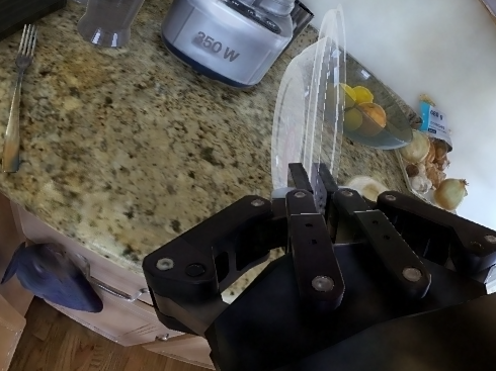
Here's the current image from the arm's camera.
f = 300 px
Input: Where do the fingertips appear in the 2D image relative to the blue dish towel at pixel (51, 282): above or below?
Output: above
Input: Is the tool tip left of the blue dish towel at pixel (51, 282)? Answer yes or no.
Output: no
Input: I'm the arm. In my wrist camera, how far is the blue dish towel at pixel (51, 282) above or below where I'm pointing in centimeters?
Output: down: 21.2 centimetres
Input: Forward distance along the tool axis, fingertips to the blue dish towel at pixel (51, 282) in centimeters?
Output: 9.6 centimetres
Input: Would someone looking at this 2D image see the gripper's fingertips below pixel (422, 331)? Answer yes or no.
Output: no
